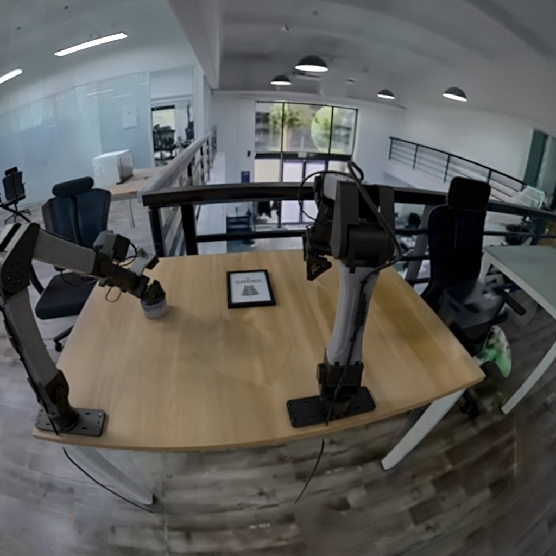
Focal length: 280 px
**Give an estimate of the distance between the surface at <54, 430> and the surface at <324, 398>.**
618 millimetres

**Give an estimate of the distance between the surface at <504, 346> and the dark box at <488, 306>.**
239 millimetres

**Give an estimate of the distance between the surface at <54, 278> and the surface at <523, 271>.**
2915 millimetres

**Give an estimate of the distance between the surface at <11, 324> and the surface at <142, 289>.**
381 millimetres

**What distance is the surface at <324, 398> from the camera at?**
529 millimetres

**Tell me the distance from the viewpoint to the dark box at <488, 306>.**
1198 millimetres

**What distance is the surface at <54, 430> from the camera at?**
417 millimetres

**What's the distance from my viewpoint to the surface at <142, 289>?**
686 millimetres

